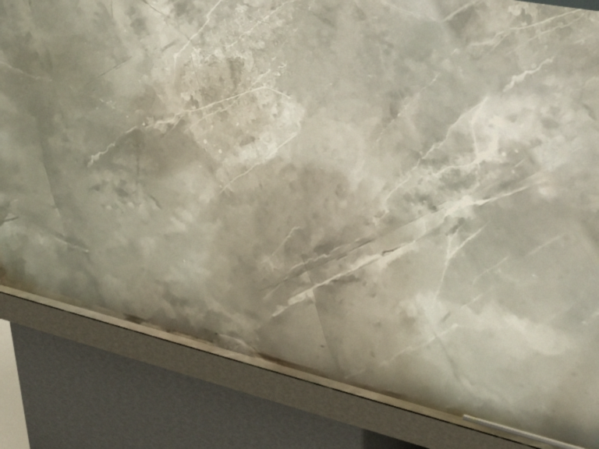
[request] How far from the surface at 403,426 is the surface at 49,411? No need to be exact.
[reply] 0.5 meters
[request] How far from the surface at 143,418 is the surface at 6,292? No need to be exact.
[reply] 0.2 meters
[request] How far from the surface at 335,425 is the surface at 260,415? No need to be exact.
[reply] 0.1 meters
[request] What distance is the surface at 335,425 from the camera at? No need to be exact.
[reply] 1.2 meters
[request] What's the range from the camera to the surface at 403,426? No need to be exact.
[reply] 1.1 meters
[request] How much distance separates the camera from the surface at 49,411? No need to be exact.
[reply] 1.4 meters
[request] From the camera, how far is the surface at 179,435? No need to be exact.
[reply] 1.3 meters
